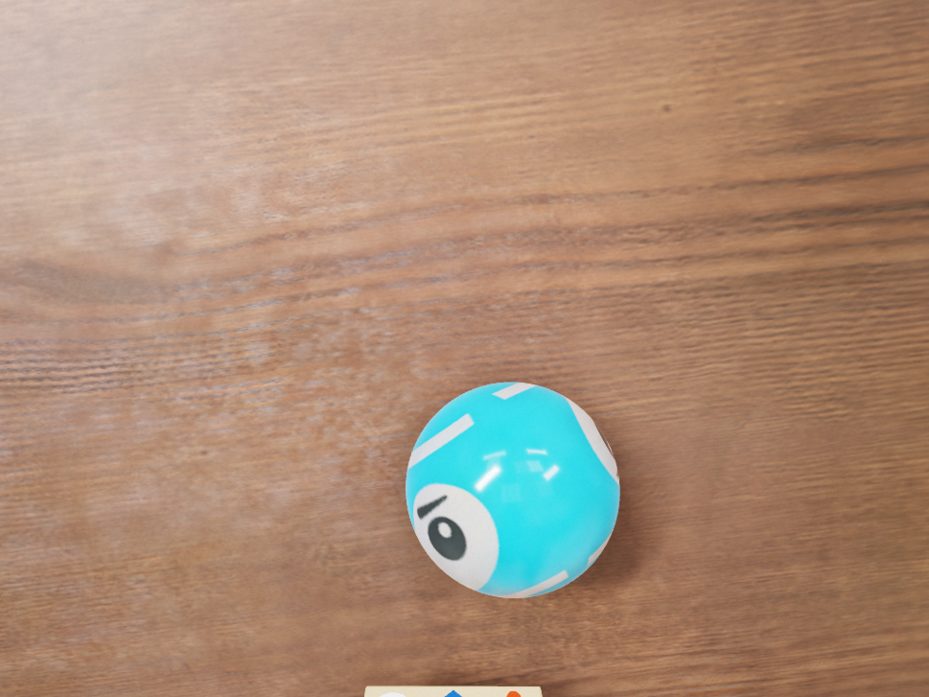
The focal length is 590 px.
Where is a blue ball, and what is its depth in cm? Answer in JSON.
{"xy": [478, 499], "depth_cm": 13.9}
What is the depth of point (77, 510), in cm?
20.0
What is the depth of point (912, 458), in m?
0.194
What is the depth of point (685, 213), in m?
0.175
